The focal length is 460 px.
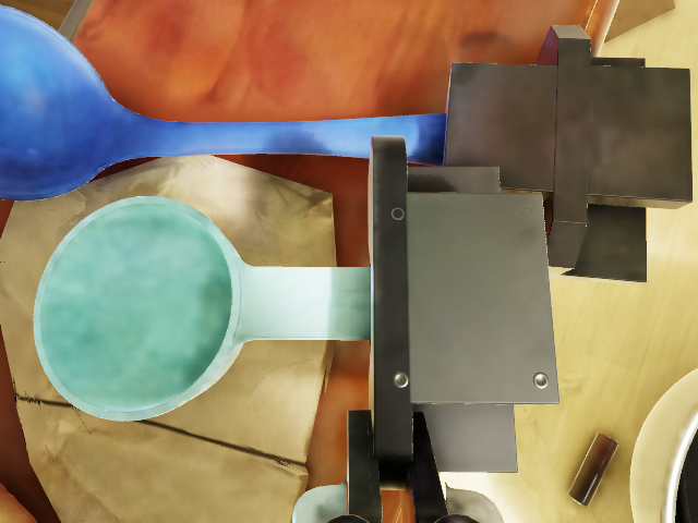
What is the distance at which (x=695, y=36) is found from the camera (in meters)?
0.373

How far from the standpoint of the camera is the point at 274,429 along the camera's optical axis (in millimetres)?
202

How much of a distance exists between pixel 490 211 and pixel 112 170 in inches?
7.89

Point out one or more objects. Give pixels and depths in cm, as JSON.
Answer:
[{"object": "turquoise scoop", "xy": [139, 300], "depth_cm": 17.6}, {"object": "battery", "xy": [602, 459], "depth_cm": 31.6}]

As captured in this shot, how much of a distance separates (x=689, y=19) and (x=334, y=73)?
0.340m

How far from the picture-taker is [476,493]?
0.104 m

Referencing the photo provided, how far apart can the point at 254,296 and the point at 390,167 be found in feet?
0.184

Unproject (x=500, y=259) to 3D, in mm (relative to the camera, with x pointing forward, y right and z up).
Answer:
(118, 39, 0)

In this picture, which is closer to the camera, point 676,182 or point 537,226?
point 537,226

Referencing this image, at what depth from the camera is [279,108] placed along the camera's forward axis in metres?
0.231

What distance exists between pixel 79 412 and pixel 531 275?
20.9 cm

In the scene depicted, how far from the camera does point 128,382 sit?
16.1 cm

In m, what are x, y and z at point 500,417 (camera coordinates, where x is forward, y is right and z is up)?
(0.142, 0.047, -0.049)

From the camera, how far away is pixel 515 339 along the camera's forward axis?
114mm

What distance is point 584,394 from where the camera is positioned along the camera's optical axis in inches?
13.28

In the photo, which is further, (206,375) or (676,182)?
(676,182)

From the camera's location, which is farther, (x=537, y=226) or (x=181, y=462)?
(x=181, y=462)

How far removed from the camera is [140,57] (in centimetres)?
24.6
